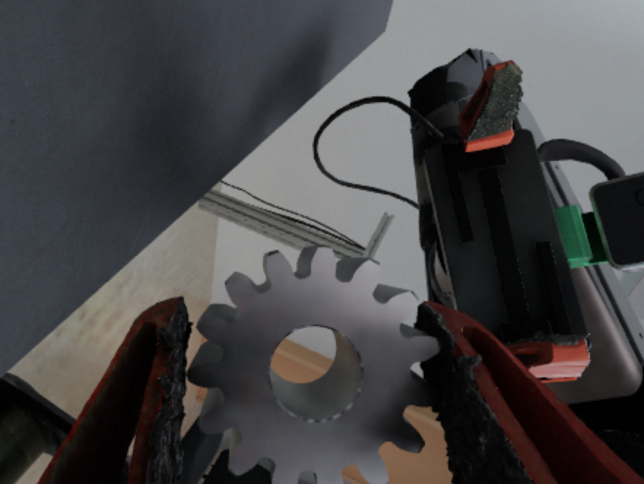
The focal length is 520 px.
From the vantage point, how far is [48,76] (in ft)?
0.865

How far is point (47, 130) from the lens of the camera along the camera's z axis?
27.8cm

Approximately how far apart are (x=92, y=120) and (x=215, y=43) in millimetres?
160

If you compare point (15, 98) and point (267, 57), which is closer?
point (15, 98)

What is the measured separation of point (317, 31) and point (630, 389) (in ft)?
1.706

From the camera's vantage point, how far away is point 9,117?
248 mm

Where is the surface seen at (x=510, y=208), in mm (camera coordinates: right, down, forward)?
(88, -17, 265)

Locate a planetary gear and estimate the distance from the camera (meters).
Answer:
(373,358), 0.088 meters

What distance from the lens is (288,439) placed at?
0.086m

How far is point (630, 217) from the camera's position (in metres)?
0.257

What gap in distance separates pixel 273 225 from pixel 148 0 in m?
1.119

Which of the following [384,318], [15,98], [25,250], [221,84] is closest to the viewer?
[384,318]

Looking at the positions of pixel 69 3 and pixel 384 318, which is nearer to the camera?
pixel 384 318

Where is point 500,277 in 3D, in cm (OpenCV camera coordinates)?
(8.1, 1.6, 25.8)

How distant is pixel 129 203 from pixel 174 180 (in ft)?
0.220

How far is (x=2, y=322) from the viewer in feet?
0.983

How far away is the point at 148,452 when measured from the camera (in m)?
0.060

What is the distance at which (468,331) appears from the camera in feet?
0.313
